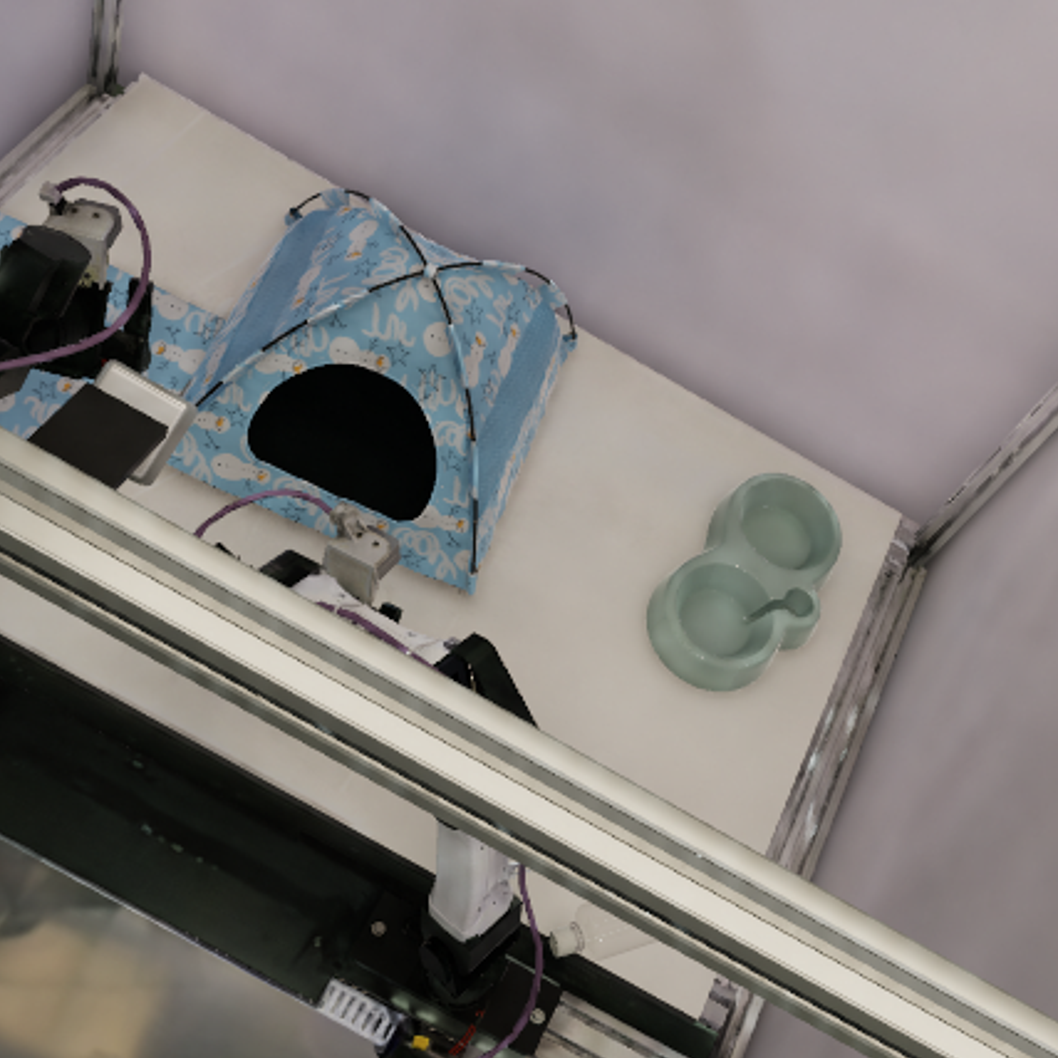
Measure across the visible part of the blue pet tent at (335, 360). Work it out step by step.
Real size ≈ 36.3 cm
Edges: (230, 316), (532, 442)
Size in the image = √((532 − 230)² + (442 − 316)²) = 327 px
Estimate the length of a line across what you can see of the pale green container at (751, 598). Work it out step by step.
Real size ≈ 16.0 cm
Edges: (702, 550), (812, 631)
Size in the image = √((812 − 702)² + (631 − 550)²) = 137 px
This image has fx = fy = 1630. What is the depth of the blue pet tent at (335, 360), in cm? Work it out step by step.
Distance from the camera = focal length × real size ÷ size in the image = 1630 × 36.3 ÷ 327 = 180.9 cm
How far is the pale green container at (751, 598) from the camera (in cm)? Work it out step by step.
Distance from the camera = focal length × real size ÷ size in the image = 1630 × 16.0 ÷ 137 = 190.4 cm
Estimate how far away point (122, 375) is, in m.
0.71
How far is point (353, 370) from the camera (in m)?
1.90
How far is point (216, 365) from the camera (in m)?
1.77
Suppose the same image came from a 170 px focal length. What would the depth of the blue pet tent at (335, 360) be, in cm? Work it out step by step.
Distance from the camera = focal length × real size ÷ size in the image = 170 × 36.3 ÷ 327 = 18.9 cm
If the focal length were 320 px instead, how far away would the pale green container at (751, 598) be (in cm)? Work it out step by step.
Distance from the camera = focal length × real size ÷ size in the image = 320 × 16.0 ÷ 137 = 37.4 cm
